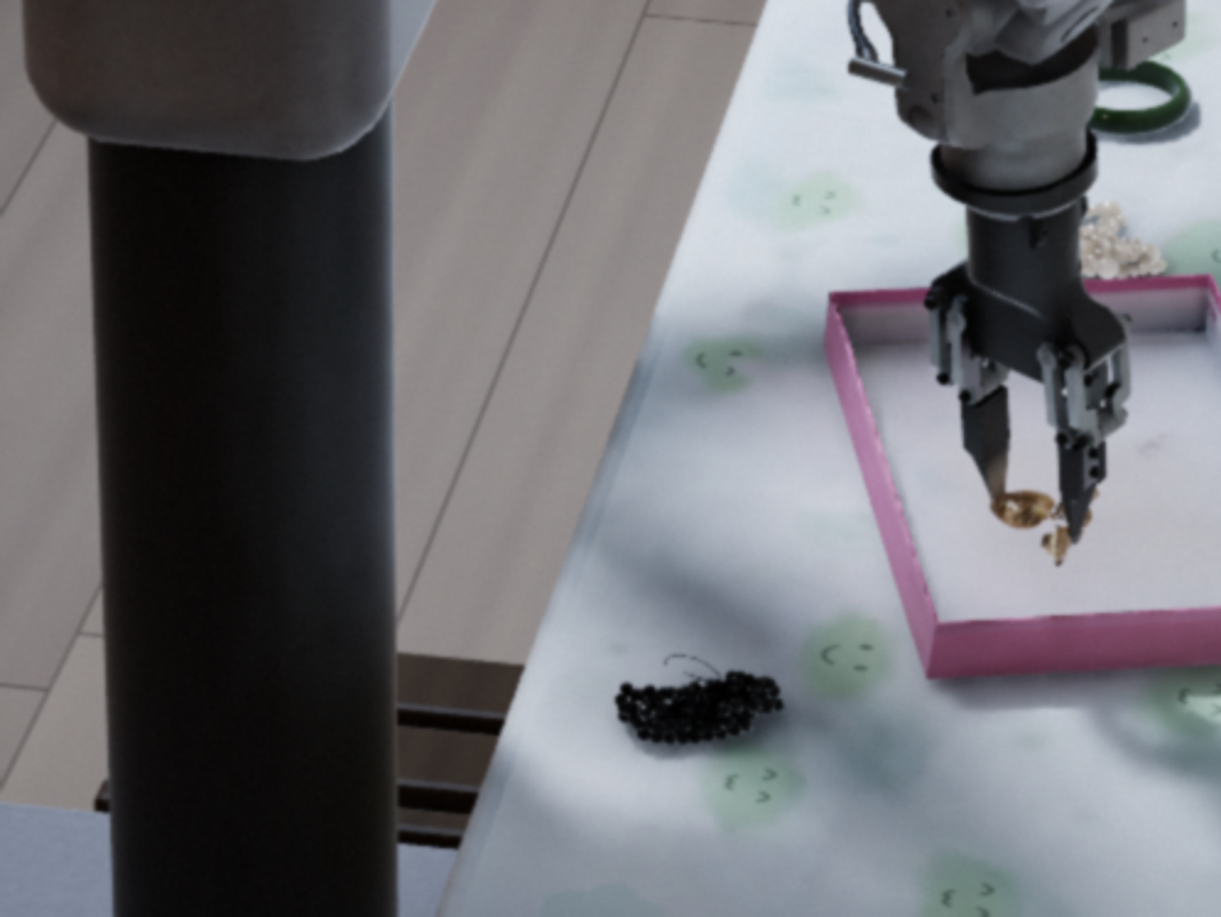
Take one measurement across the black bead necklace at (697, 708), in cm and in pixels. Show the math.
True size ≈ 7.2 cm
Edge pixels: (618, 717), (781, 699)
Size in the image = sqrt((781 - 618)^2 + (717 - 699)^2) = 164 px
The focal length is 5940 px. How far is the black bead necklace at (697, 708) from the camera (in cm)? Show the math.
Depth = focal length * true size / size in the image = 5940 * 7.2 / 164 = 260.8 cm
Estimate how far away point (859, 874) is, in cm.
251.0
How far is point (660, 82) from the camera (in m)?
4.334
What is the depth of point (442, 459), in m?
3.840
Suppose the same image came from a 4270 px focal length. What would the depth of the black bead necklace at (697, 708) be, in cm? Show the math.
Depth = focal length * true size / size in the image = 4270 * 7.2 / 164 = 187.5 cm
